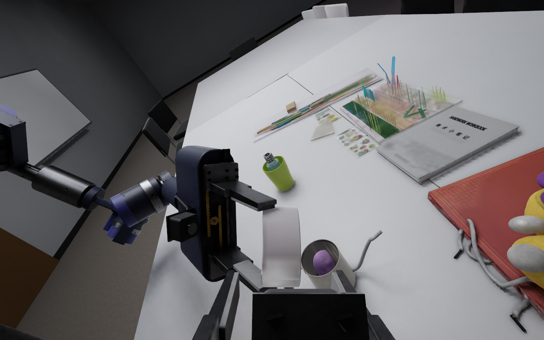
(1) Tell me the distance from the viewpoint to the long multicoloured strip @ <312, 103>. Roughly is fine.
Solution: About 108 cm
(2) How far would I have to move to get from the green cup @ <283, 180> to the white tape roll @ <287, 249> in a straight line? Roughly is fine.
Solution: About 54 cm
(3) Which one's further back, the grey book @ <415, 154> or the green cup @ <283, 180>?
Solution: The green cup
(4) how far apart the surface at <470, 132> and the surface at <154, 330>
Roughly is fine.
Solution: About 89 cm
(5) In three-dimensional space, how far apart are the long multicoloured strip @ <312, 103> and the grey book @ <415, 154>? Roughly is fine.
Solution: About 58 cm
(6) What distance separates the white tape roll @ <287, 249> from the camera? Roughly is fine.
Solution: About 18 cm
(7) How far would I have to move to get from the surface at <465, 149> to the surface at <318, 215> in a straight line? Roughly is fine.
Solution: About 36 cm
